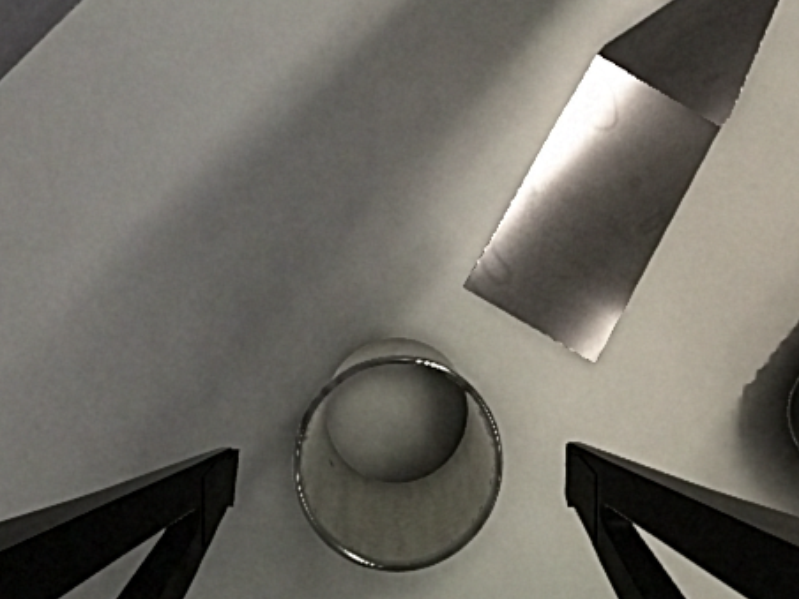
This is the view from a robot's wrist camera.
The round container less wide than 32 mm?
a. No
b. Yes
a
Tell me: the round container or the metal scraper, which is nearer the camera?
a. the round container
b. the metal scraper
a
